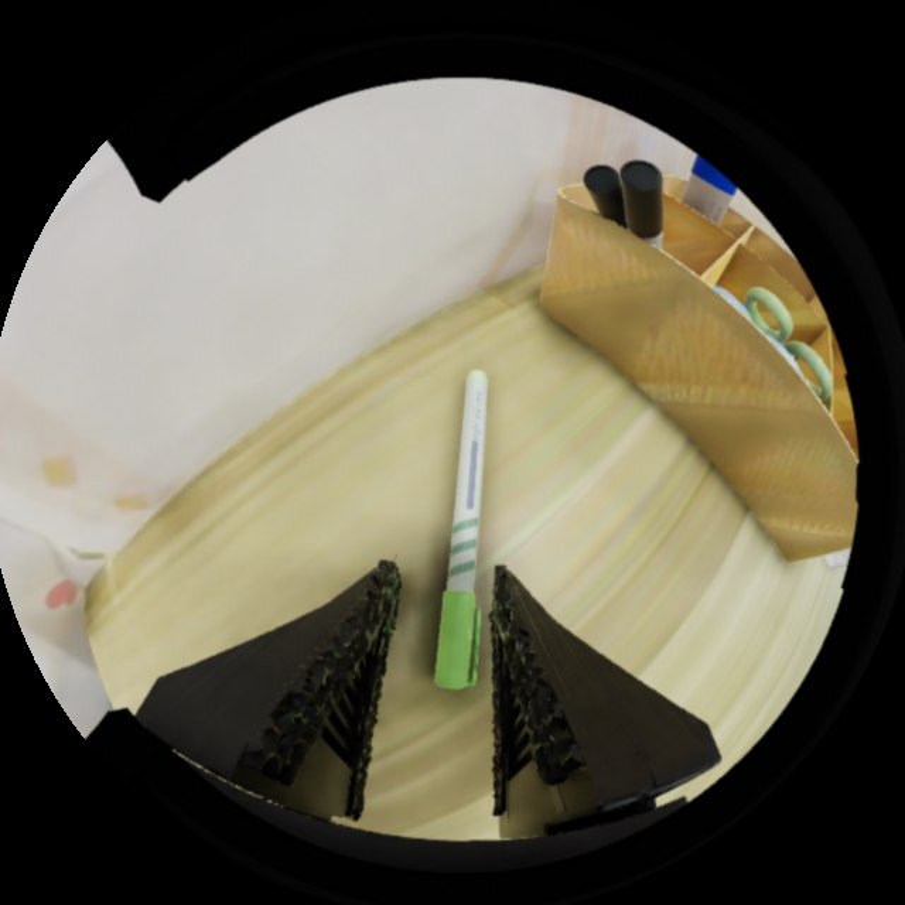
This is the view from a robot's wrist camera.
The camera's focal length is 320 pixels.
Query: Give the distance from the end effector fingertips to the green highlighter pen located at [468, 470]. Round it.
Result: 5 cm
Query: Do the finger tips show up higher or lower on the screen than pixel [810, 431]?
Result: lower
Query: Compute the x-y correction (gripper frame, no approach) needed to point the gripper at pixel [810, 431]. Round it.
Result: right by 16 cm, up by 5 cm
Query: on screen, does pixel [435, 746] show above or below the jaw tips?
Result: below
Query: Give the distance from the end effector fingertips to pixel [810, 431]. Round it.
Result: 16 cm
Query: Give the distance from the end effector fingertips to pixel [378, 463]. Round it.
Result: 7 cm
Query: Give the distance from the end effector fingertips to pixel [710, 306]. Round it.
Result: 15 cm
